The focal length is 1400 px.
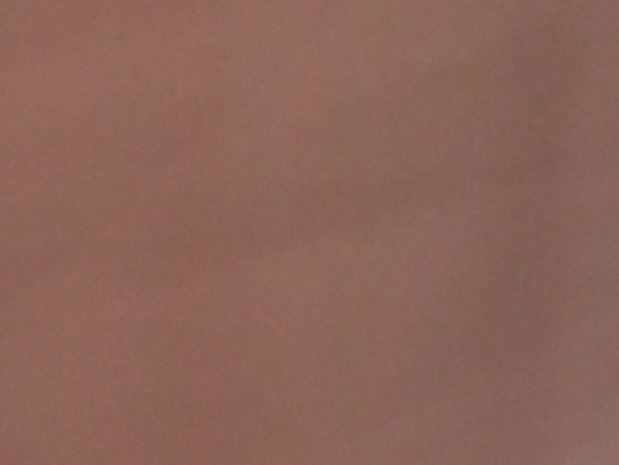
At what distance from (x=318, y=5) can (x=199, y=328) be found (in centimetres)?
2.2

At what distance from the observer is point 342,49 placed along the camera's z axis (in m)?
0.08

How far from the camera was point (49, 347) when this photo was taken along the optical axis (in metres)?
0.08

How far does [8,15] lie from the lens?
0.07 m

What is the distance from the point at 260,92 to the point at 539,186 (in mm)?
24

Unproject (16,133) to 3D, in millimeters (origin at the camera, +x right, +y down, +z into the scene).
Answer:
(-16, -5, 76)

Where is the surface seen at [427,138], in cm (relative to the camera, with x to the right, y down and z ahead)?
(0.8, -0.6, 9.0)

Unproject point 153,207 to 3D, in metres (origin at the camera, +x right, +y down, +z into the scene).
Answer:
(-0.009, -0.001, 0.083)

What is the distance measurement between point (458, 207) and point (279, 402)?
0.02 metres

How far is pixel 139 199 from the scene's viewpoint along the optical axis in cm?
8.2

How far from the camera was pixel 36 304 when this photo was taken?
0.267ft

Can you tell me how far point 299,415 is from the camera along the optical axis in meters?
0.10

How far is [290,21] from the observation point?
0.268 ft

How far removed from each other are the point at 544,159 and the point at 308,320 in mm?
20

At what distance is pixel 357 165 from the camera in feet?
0.29

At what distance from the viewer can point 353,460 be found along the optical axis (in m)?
0.10

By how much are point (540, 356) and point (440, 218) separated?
1.7cm

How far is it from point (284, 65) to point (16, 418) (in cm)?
2.7
